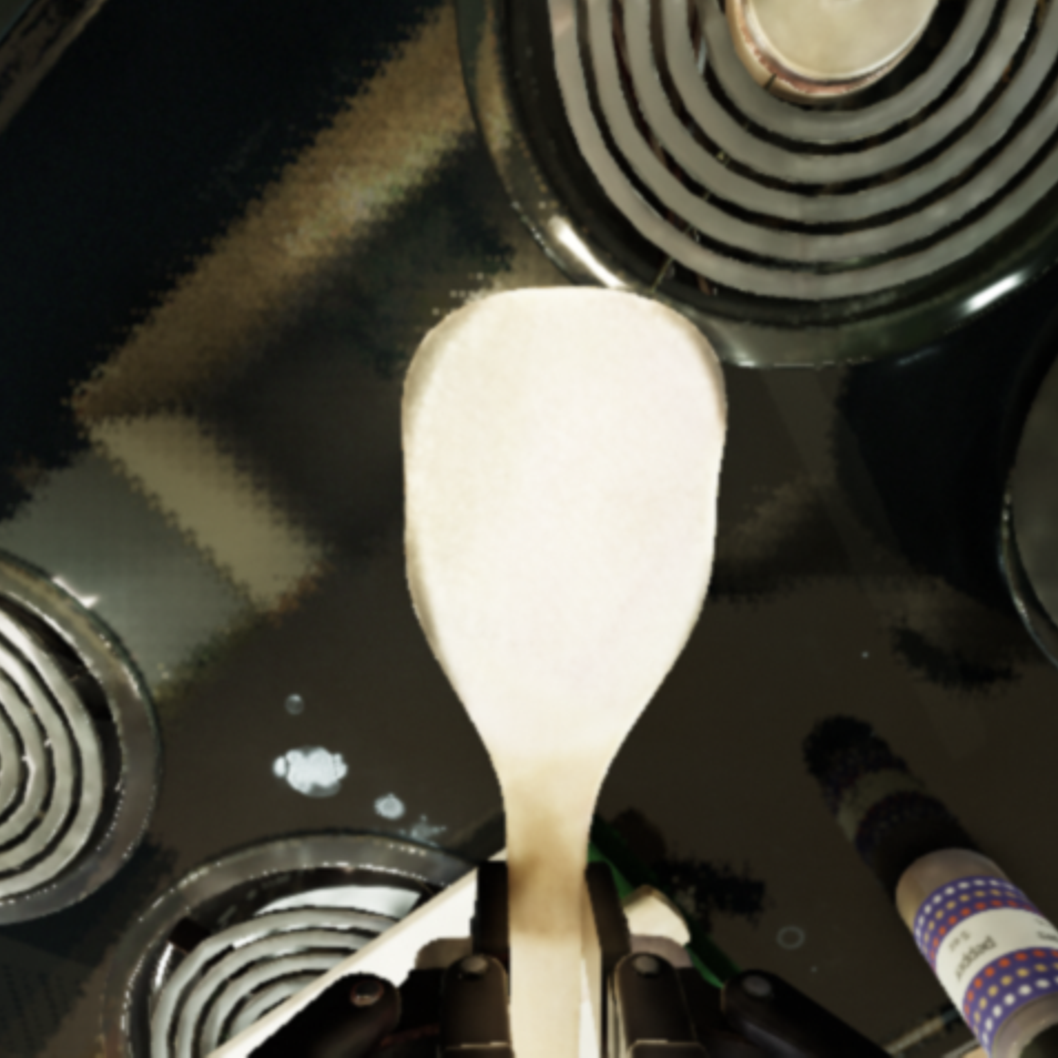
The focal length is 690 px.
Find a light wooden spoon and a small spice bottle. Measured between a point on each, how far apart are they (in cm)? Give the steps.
Light wooden spoon: at (522, 566), depth ≈ 14.2 cm
Small spice bottle: at (1025, 961), depth ≈ 23.3 cm
Offset in the image plane ≈ 22.2 cm
Depth offset = 23.3 - 14.2 = 9.1 cm
Straight-line distance = √(offset in the image plane² + depth offset²) = √(22.2² + 9.1²) = 24.0 cm
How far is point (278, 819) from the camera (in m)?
0.303
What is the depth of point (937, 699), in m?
0.273
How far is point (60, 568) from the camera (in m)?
0.280
